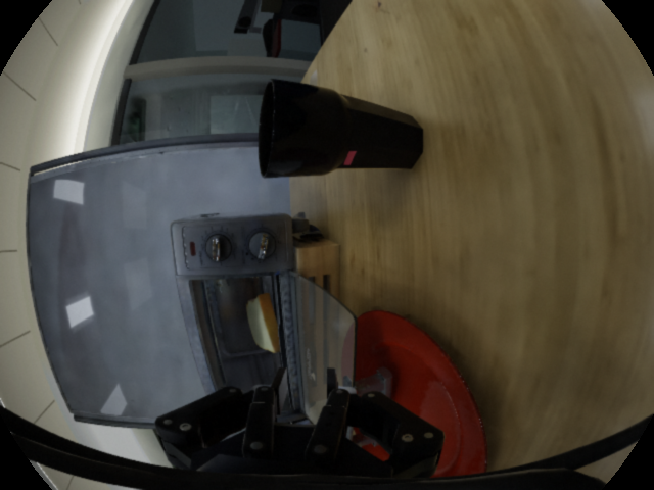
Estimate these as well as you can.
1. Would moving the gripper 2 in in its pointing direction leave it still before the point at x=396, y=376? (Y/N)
Y
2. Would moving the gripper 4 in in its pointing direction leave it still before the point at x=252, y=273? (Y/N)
Y
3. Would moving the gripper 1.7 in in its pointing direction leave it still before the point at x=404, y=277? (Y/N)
Y
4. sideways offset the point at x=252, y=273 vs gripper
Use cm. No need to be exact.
left by 9 cm
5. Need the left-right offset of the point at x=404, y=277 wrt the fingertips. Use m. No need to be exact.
right by 0.09 m
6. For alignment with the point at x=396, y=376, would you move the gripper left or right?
right
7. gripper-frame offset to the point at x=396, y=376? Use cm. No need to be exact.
right by 9 cm, then down by 4 cm, then forward by 8 cm
